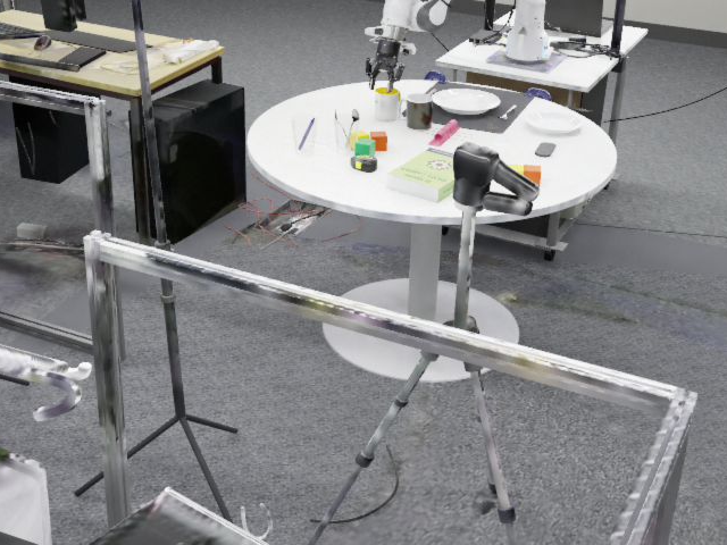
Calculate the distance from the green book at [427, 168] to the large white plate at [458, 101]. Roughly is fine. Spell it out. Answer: Seventy centimetres.
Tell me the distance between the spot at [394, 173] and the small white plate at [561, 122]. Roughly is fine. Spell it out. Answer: Eighty-two centimetres.
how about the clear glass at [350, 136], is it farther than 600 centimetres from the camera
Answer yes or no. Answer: No.
